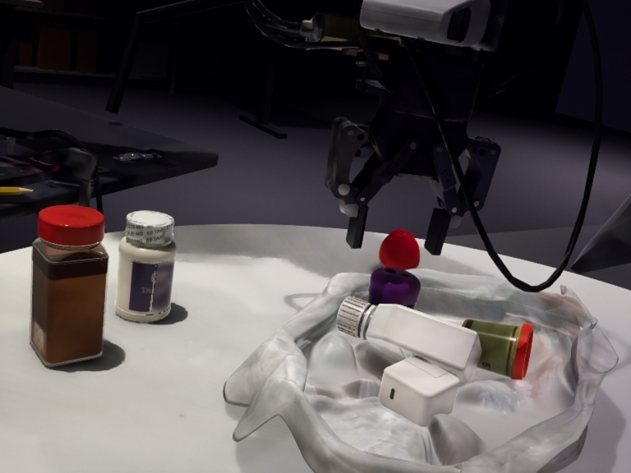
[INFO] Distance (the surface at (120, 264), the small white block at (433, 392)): 270 millimetres.
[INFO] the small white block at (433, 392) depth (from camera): 489 millimetres.
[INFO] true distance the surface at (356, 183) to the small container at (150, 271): 183 millimetres.
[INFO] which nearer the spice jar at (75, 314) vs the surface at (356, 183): The spice jar at (75, 314).
